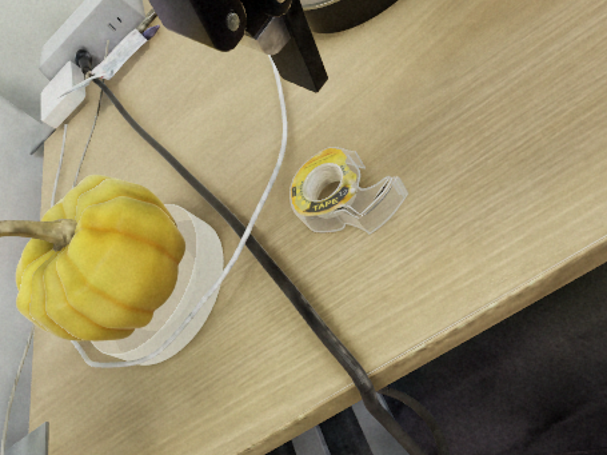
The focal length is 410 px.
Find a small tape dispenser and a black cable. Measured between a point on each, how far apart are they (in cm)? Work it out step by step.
Small tape dispenser: at (383, 206), depth ≈ 24.2 cm
Black cable: at (323, 330), depth ≈ 22.8 cm
Difference in the image plane ≈ 8.1 cm
Depth difference = 24.2 − 22.8 = 1.4 cm
Straight-line distance = √(difference in the image plane² + depth difference²) = √(8.1² + 1.4²) = 8.2 cm
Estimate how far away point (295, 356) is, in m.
0.251
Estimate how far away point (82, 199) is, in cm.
27.0
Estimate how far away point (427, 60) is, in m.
0.286
